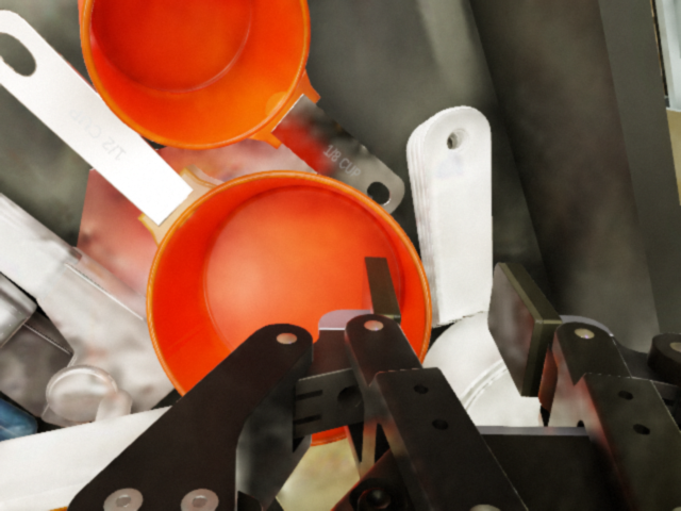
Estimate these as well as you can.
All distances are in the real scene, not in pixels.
What is the distance between the spot at (317,84) and the spot at (509,448), measured point to point? Approximately 0.135 metres.
In terms of depth, which comes first from the camera: the spot at (657,12) or the spot at (509,448)? The spot at (509,448).
Along the viewing direction, how far away is the spot at (333,65)? Approximately 0.191 metres.
Where along the depth axis is the spot at (658,509), counting from the camera? Approximately 0.076 metres.
